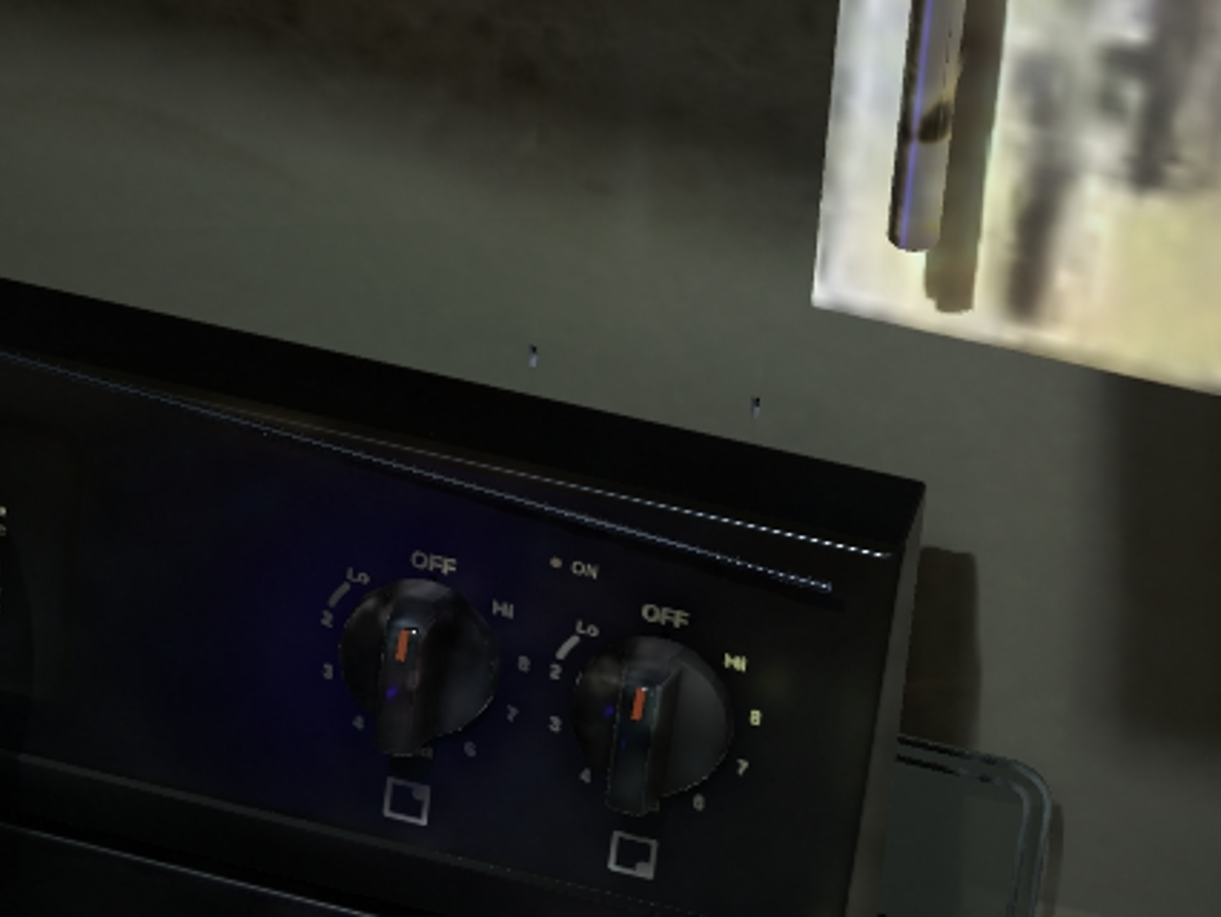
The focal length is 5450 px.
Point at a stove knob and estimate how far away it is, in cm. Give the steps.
Position in the image: (445, 683)
Edge pixels: (385, 584), (452, 730)
Span in pixels = sqrt((452 - 385)^2 + (730 - 584)^2) = 161 px
Actual span: about 5.0 cm
Depth = focal length * actual span / span in pixels = 5450 * 5.0 / 161 = 169.3 cm
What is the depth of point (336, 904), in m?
1.76
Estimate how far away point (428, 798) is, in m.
1.69
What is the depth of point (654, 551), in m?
1.63
